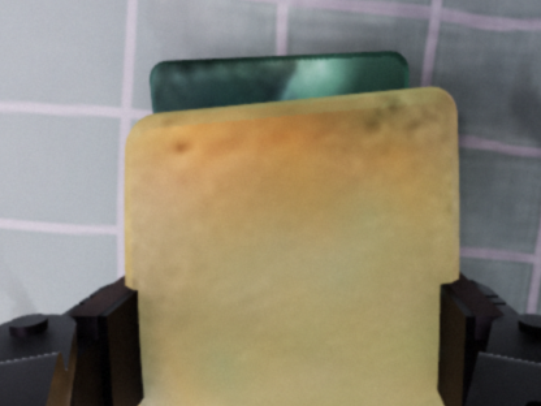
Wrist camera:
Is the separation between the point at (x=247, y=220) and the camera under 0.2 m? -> Yes.
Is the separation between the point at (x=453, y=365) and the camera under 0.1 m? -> Yes.
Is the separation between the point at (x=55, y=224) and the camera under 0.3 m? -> Yes.
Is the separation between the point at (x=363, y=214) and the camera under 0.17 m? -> Yes.
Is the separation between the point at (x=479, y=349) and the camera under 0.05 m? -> No.
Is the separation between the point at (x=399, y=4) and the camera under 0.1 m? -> No.
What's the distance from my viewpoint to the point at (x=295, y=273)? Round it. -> About 0.09 m.
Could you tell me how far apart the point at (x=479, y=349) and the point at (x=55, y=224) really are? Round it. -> About 0.14 m.
